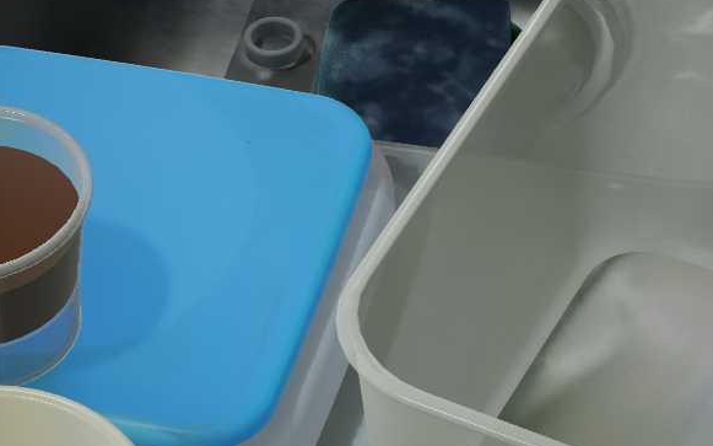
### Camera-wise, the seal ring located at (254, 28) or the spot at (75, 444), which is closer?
The spot at (75, 444).

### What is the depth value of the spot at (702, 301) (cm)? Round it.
88 centimetres.

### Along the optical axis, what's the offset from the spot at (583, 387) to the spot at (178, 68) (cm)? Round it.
28 centimetres.

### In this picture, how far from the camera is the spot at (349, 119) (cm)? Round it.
89 centimetres.

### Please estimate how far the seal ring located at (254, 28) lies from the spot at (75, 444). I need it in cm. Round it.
43 centimetres.

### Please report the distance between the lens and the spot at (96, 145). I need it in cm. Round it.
88 centimetres.

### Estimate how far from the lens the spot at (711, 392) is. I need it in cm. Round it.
85 centimetres.

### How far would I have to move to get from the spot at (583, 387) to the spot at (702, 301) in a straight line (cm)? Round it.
5 centimetres.

